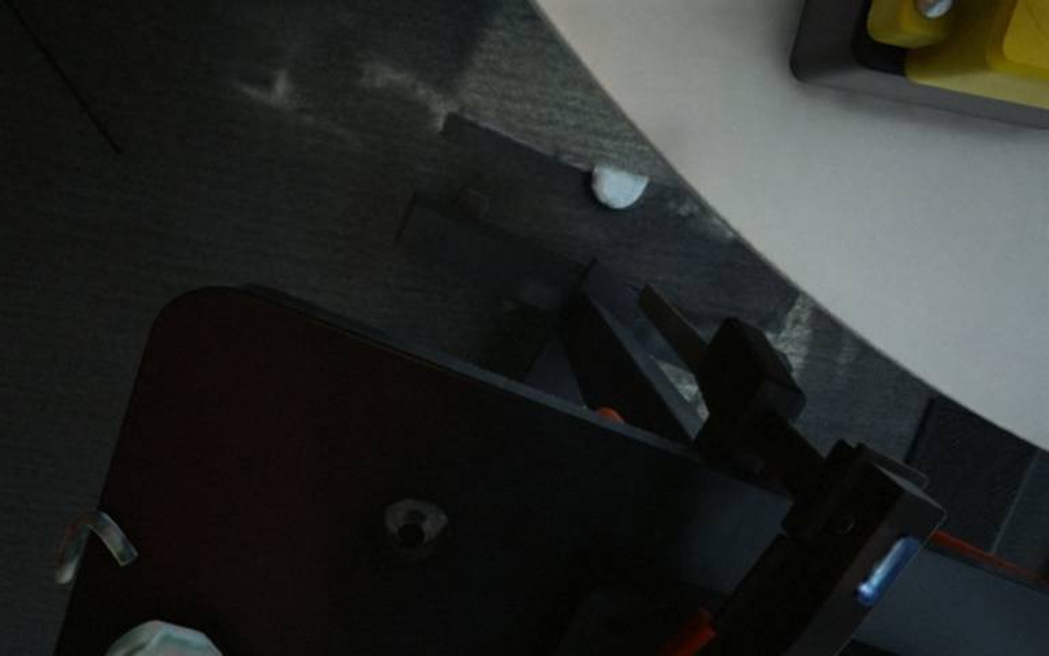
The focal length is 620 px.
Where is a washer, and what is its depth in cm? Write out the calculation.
Pixel: (387, 515)
Edge pixels: (371, 533), (450, 533)
Apparent span = 450 - 371 = 79 px
True span ≈ 2.5 cm
Depth = focal length · true span / apparent span = 620 · 2.5 / 79 = 19.6 cm
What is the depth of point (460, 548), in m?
0.202
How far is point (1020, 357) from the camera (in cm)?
19.1
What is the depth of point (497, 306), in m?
1.042
